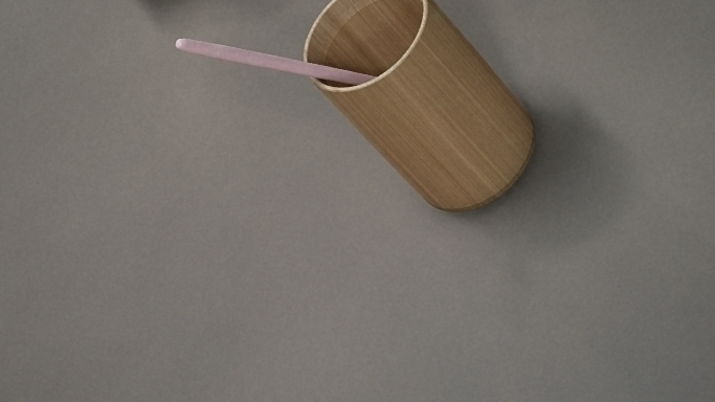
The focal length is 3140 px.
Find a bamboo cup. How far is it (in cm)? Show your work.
Pixel: (486, 150)
Edges: (369, 142), (473, 46)
Size in pixels = √((473 - 369)² + (142 - 46)²) = 142 px
Actual size ≈ 7.9 cm
Depth = focal length × actual size / size in pixels = 3140 × 7.9 / 142 = 174.7 cm
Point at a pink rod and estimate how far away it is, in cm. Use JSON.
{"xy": [345, 75], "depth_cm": 174.2}
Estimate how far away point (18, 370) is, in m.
1.931
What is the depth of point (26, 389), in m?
1.916
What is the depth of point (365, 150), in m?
1.876
